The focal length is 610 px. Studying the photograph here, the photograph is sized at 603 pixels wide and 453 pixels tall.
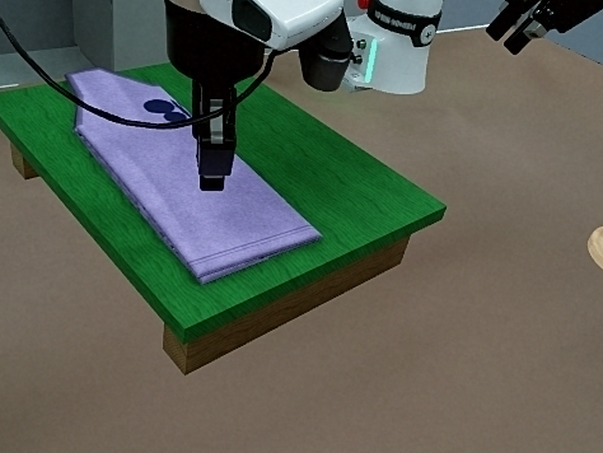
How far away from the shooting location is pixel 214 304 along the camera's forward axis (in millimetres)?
528

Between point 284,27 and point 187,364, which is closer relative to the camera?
point 284,27

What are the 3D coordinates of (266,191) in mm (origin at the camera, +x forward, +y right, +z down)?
(662, -38, -38)

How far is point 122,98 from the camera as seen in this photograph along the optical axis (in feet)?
2.53

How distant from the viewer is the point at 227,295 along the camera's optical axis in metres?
0.54

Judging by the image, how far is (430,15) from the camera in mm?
1077

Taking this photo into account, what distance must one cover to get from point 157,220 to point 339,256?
7.16 inches

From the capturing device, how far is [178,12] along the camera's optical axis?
0.41 m

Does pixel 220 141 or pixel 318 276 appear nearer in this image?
pixel 220 141

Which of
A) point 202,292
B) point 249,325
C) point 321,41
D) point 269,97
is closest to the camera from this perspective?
point 321,41

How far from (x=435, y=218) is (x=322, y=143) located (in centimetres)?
17.4

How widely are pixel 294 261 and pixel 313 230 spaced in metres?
0.05

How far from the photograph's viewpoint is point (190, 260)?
0.55 m

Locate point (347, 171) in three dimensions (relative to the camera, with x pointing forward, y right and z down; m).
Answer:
(0.742, 0.055, -0.066)

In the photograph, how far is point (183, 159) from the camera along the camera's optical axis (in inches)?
26.91

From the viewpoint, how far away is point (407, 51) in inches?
43.44

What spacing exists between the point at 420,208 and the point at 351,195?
79 mm
